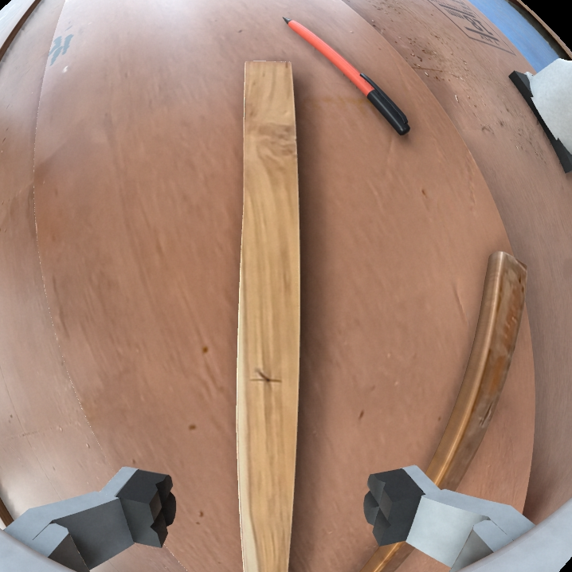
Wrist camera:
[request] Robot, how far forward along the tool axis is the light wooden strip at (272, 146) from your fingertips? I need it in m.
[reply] approx. 0.054m
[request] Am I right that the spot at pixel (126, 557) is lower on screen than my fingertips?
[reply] yep
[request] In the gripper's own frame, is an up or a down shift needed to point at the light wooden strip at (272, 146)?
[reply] up
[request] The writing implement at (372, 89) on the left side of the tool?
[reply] nope
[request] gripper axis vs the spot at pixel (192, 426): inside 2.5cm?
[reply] nope
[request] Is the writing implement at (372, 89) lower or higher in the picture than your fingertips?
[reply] higher
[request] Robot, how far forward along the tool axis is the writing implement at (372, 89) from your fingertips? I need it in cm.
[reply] approx. 5.8cm
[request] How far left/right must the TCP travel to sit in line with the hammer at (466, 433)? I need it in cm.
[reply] 11.3cm right
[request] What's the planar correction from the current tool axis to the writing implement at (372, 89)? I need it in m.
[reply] 0.067m right / 0.196m up
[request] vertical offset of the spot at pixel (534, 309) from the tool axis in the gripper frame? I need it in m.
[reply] 0.053m up
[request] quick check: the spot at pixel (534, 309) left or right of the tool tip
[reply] right
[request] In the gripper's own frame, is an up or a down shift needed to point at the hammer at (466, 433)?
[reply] down
